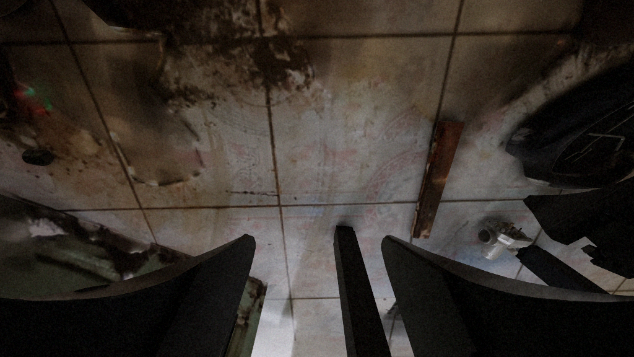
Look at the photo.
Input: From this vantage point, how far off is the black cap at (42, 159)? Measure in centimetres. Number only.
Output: 36.2
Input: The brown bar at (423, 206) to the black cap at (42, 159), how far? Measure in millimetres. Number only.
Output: 732
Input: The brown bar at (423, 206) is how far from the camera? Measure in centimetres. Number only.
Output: 40.7
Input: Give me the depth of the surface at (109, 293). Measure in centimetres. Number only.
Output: 4.6
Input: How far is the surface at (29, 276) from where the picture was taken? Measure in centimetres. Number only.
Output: 32.8
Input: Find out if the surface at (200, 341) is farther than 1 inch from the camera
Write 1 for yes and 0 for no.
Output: 1
